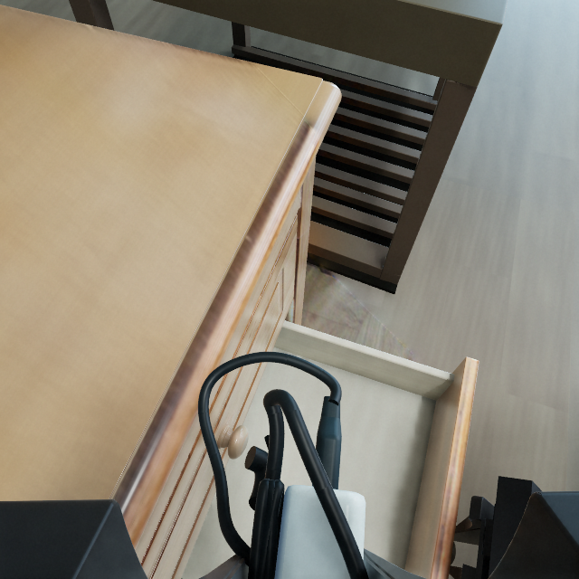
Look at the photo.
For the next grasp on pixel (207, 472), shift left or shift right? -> Left
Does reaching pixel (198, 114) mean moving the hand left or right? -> Left
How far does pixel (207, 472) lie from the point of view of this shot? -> Roughly 38.2 centimetres
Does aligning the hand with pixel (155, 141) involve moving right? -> No
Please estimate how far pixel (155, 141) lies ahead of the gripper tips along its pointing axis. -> Roughly 23.6 centimetres
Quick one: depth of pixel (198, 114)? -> Roughly 33.9 centimetres
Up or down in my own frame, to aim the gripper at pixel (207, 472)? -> Down
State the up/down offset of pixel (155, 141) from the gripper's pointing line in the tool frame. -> 11.0 centimetres up
